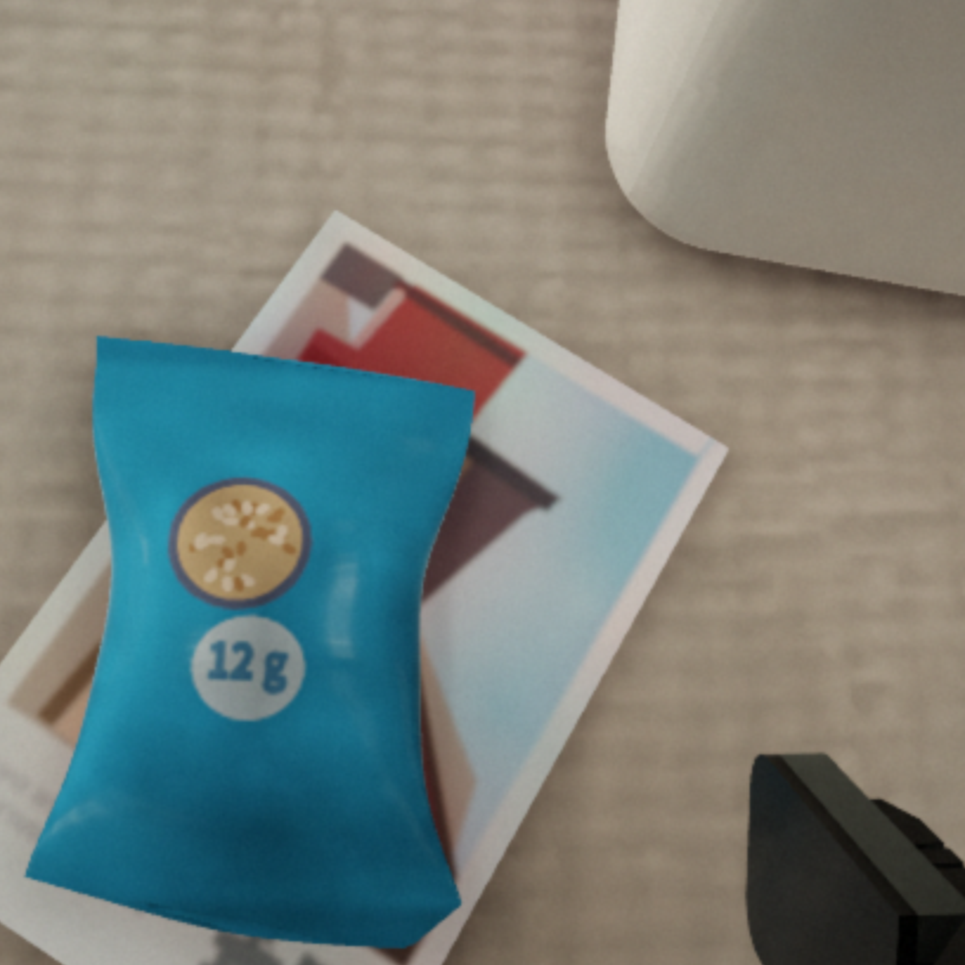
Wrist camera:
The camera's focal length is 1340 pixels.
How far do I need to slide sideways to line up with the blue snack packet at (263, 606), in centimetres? left: 1.3
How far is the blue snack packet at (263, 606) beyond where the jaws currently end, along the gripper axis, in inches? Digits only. 2.9
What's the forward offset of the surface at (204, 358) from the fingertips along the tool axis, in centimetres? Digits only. 10.7
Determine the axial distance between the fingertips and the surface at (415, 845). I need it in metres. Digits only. 0.070
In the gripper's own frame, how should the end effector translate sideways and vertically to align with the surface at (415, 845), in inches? right: 0.4, down: 1.4
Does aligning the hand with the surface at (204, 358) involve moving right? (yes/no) No.
